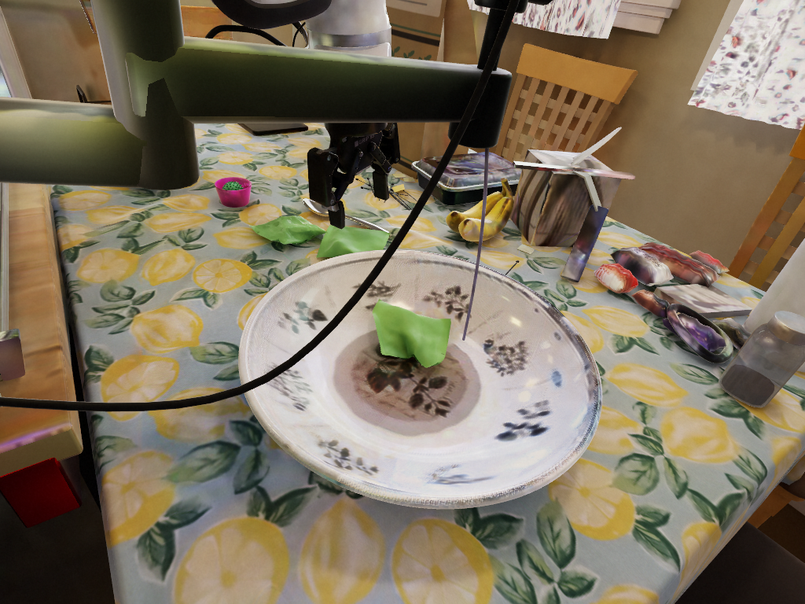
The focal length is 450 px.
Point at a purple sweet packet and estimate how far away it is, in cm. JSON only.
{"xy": [707, 341], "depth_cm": 56.8}
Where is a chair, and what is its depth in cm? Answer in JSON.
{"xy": [567, 68], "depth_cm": 145.2}
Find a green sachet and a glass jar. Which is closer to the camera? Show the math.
Green sachet: pixel (293, 234), depth: about 68.8 cm
Glass jar: pixel (760, 373), depth: about 49.1 cm
Compare the depths: 49.1 < 68.8
Answer: glass jar
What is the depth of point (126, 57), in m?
0.14
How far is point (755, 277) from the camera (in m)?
1.11
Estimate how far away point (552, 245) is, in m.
0.78
